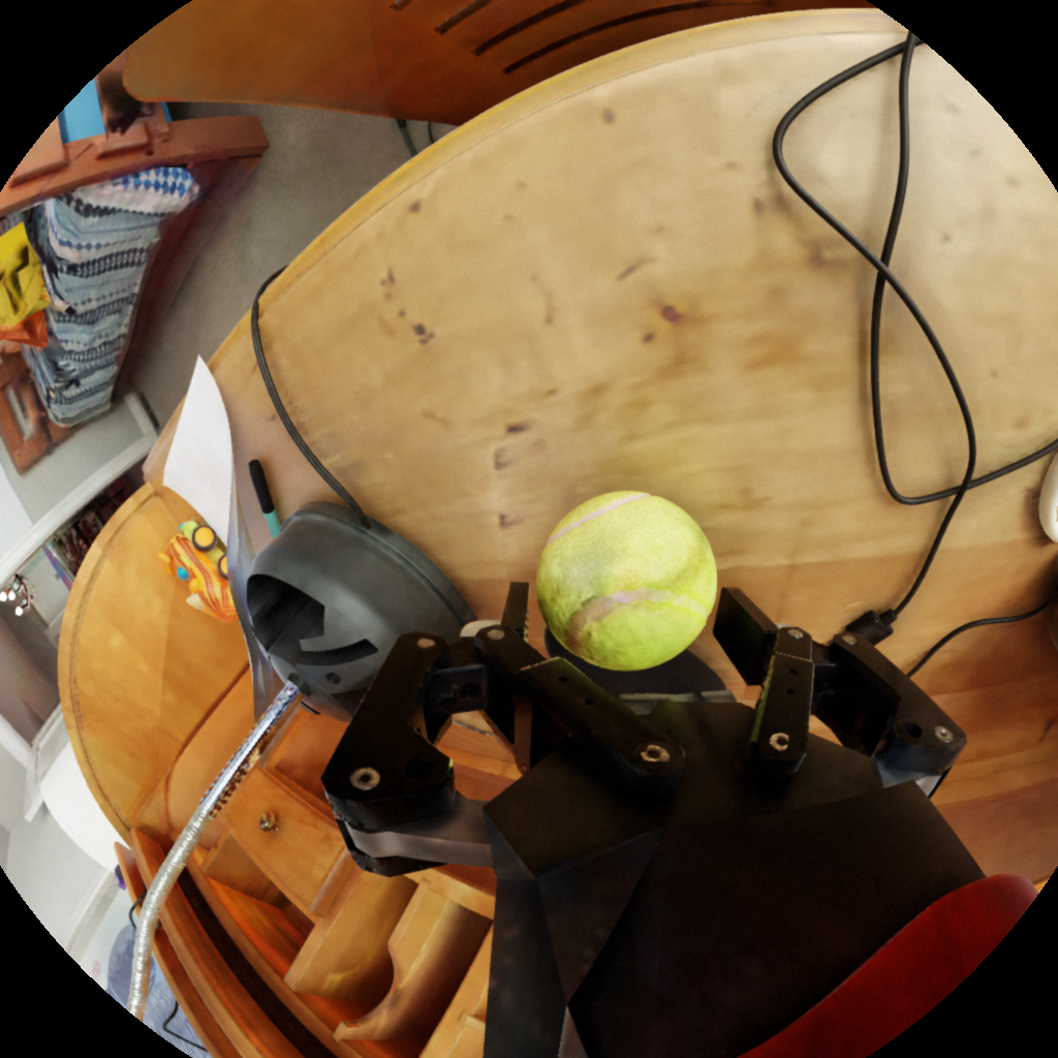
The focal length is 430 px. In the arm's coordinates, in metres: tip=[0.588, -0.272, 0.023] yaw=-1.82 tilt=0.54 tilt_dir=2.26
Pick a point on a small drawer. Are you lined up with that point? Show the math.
Small drawer: pixel (265, 805)
Where the gripper would land: (631, 571)
Offset right in the picture ≈ -0.268 m
Offset up in the picture ≈ -0.306 m
Picture right, in the arm's axes = (cos(yaw), sin(yaw)) = (cos(-1.82), sin(-1.82)) = (-0.247, -0.969)
Picture up, in the arm's axes = (-sin(yaw), cos(yaw)) = (0.969, -0.247)
Move = offset right × picture right + offset up × picture up = -0.268 × (-0.247, -0.969) + (-0.306) × (0.969, -0.247) = (-0.230, 0.335) m
Target = tip + move = (0.588, -0.272) + (-0.230, 0.335) = (0.358, 0.063) m
Distance to move = √((-0.230)² + 0.335²) = 0.406 m
Lined up (within 0.02 m)? 0.406 ≥ 0.02, so no
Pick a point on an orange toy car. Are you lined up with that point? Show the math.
Orange toy car: pixel (210, 572)
Where the gripper would land: (631, 571)
Offset right in the picture ≈ -0.384 m
Offset up in the picture ≈ -0.142 m
Picture right, in the arm's axes = (cos(yaw), sin(yaw)) = (cos(-1.82), sin(-1.82)) = (-0.247, -0.969)
Picture up, in the arm's axes = (-sin(yaw), cos(yaw)) = (0.969, -0.247)
Move = offset right × picture right + offset up × picture up = -0.384 × (-0.247, -0.969) + (-0.142) × (0.969, -0.247) = (-0.043, 0.407) m
Target = tip + move = (0.588, -0.272) + (-0.043, 0.407) = (0.545, 0.135) m
Distance to move = √((-0.043)² + 0.407²) = 0.409 m
Lined up (within 0.02 m)? 0.409 ≥ 0.02, so no
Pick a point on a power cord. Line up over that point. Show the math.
Power cord: pixel (299, 441)
Where the gripper would land: (631, 571)
Offset right in the picture ≈ -0.170 m
Offset up in the picture ≈ 0.033 m
Picture right, in the arm's axes = (cos(yaw), sin(yaw)) = (cos(-1.82), sin(-1.82)) = (-0.247, -0.969)
Picture up, in the arm's axes = (-sin(yaw), cos(yaw)) = (0.969, -0.247)
Move = offset right × picture right + offset up × picture up = -0.170 × (-0.247, -0.969) + 0.033 × (0.969, -0.247) = (0.074, 0.157) m
Target = tip + move = (0.588, -0.272) + (0.074, 0.157) = (0.662, -0.115) m
Distance to move = √(0.074² + 0.157²) = 0.174 m
Already lined up (within 0.02 m)? 0.174 ≥ 0.02, so no
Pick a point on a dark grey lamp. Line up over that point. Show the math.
Dark grey lamp: pixel (378, 594)
Where the gripper would land: (631, 571)
Offset right in the picture ≈ -0.117 m
Offset up in the picture ≈ -0.035 m
Picture right, in the arm's axes = (cos(yaw), sin(yaw)) = (cos(-1.82), sin(-1.82)) = (-0.247, -0.969)
Picture up, in the arm's axes = (-sin(yaw), cos(yaw)) = (0.969, -0.247)
Move = offset right × picture right + offset up × picture up = -0.117 × (-0.247, -0.969) + (-0.035) × (0.969, -0.247) = (-0.005, 0.122) m
Target = tip + move = (0.588, -0.272) + (-0.005, 0.122) = (0.583, -0.150) m
Distance to move = √((-0.005)² + 0.122²) = 0.122 m
Already lined up (within 0.02 m)? 0.122 ≥ 0.02, so no
